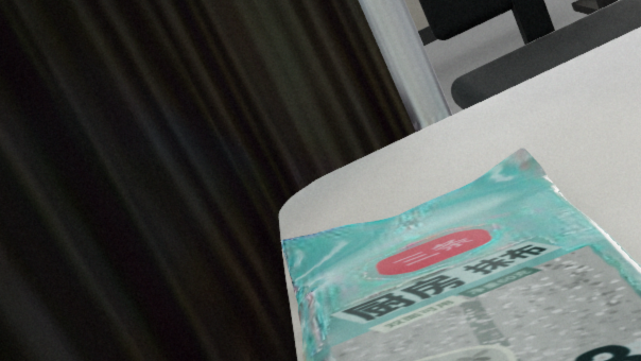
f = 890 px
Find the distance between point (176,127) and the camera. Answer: Close to 70.4cm.
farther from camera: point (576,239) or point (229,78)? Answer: Point (229,78) is more distant.
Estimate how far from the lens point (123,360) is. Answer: The camera is 68.9cm from point (123,360).
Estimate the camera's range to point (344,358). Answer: 42.7cm.
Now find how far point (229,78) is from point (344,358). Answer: Best guess: 35.6cm.
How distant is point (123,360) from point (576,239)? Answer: My estimate is 38.9cm.
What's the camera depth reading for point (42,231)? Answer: 65.5cm from the camera.
